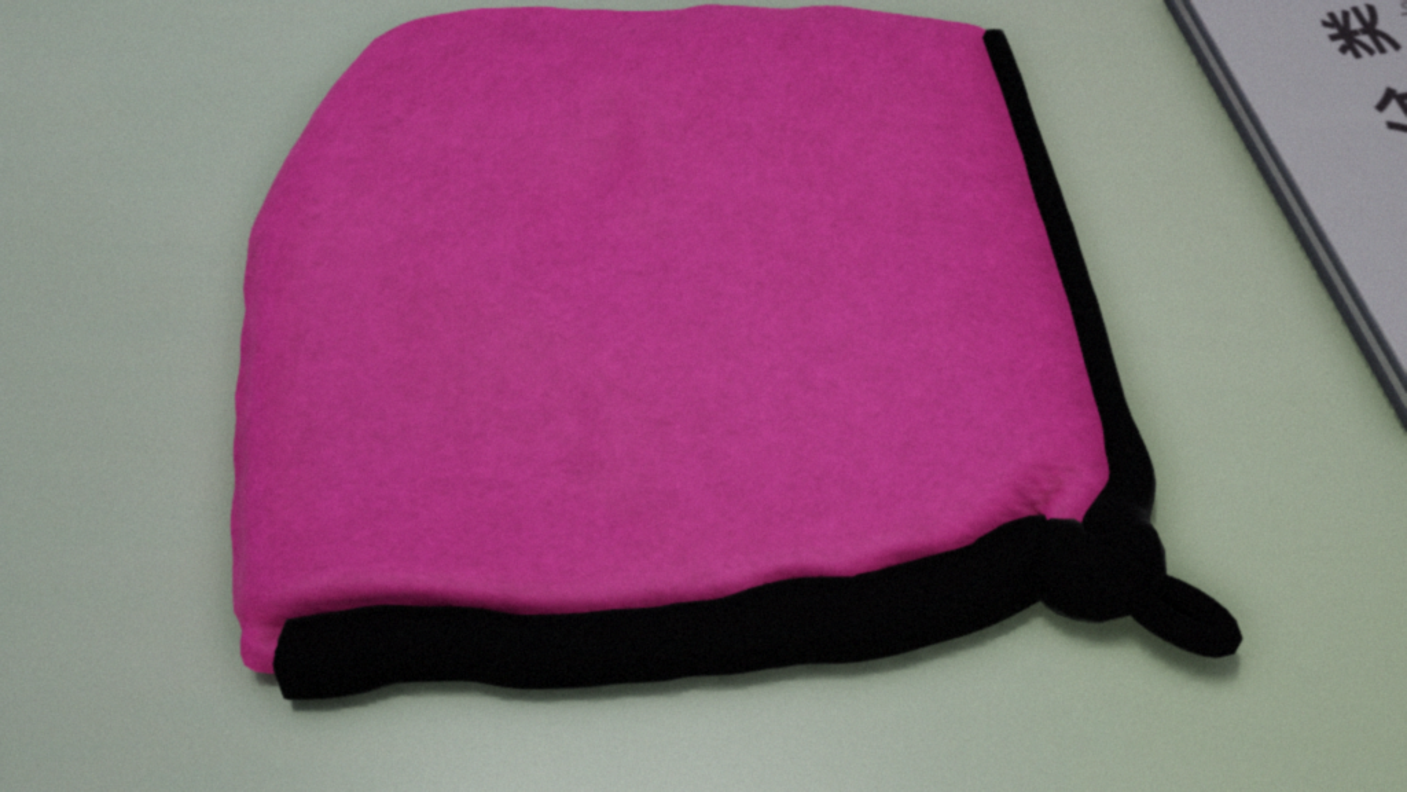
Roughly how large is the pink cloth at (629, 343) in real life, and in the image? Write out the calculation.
Actual span ~ 16.9 cm
Opposite edges: (240, 360), (1104, 323)
Span in pixels = sqrt((1104 - 240)**2 + (360 - 323)**2) = 865 px
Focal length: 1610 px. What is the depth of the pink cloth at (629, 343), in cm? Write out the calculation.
Depth = focal length * actual span / span in pixels = 1610 * 16.9 / 865 = 31.5 cm
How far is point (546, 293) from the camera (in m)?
0.318
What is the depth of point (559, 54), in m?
0.359
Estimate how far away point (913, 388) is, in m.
0.299
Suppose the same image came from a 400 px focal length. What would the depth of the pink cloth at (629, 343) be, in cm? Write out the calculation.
Depth = focal length * actual span / span in pixels = 400 * 16.9 / 865 = 7.8 cm
